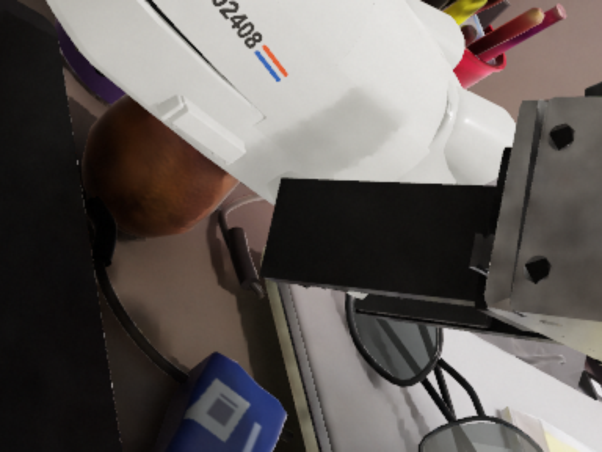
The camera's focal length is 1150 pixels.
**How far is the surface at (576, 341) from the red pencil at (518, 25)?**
0.255 m

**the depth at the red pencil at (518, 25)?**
0.476 m

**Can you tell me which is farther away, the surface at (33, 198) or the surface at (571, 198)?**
the surface at (33, 198)

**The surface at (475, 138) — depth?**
0.352 m

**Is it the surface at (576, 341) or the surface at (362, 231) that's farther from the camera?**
the surface at (362, 231)

